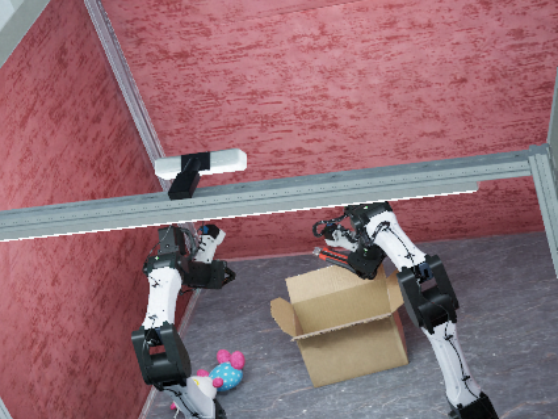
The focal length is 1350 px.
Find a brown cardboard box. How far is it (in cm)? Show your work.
Location: (351, 330)
Endpoints: (328, 266), (355, 376)
Apparent span = sqrt((355 - 328)^2 + (376 - 266)^2) = 113 px
True span ≈ 26.6 cm
Distance = focal length * true span / apparent span = 1350 * 26.6 / 113 = 317.8 cm
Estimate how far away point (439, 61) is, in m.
3.169
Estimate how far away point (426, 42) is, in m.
3.148
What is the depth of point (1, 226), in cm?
243.6
